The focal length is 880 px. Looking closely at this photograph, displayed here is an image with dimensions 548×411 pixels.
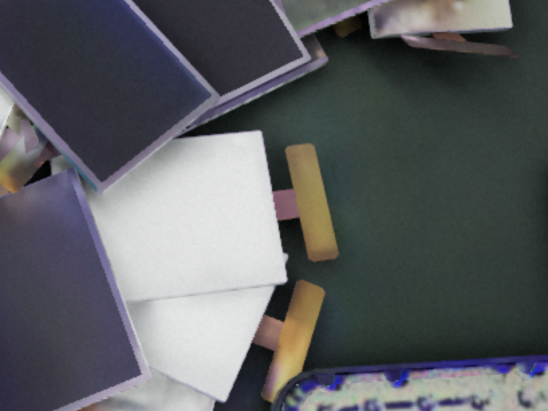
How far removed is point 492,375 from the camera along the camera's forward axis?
0.185m

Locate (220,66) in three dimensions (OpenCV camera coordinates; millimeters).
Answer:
(-12, -31, 193)

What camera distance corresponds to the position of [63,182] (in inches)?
6.92

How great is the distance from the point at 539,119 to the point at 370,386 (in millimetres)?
79

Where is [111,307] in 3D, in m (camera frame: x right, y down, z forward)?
(-0.032, 0.020, 0.170)

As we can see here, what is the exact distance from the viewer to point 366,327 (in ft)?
0.632

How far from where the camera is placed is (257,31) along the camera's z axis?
19.7cm

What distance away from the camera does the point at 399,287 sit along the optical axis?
0.644 ft

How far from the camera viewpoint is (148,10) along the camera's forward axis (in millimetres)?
193

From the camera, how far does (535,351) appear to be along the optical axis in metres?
0.198

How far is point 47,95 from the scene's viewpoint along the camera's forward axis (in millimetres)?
171

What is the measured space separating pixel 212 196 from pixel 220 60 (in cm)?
3.1

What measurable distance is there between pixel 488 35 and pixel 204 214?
0.086 metres

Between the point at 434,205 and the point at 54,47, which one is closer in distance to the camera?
the point at 54,47

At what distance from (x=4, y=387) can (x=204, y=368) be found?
0.129 feet

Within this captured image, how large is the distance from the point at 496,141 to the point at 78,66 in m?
0.099

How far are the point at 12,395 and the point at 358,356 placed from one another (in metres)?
0.073

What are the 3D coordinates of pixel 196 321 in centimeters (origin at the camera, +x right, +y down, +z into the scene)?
(-1.6, 2.4, 17.9)

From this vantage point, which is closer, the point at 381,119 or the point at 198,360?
the point at 198,360

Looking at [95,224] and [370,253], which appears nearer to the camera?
[95,224]

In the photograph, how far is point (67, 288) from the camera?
0.171 meters
